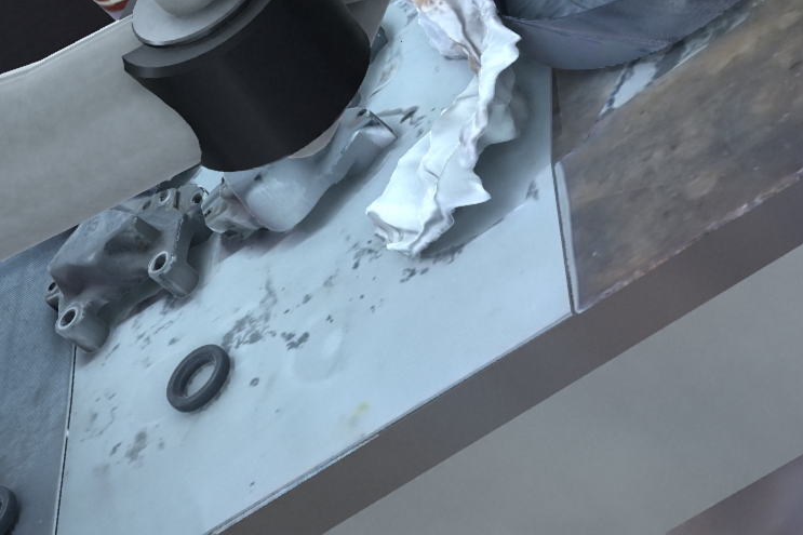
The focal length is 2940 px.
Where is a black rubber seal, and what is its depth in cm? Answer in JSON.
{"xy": [177, 389], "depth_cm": 173.5}
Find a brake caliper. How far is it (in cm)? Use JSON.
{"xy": [160, 233], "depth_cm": 181.7}
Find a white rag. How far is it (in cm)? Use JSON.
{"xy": [442, 3], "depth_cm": 175.5}
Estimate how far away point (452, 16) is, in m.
1.75
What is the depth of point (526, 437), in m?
2.74
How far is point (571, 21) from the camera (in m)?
1.67
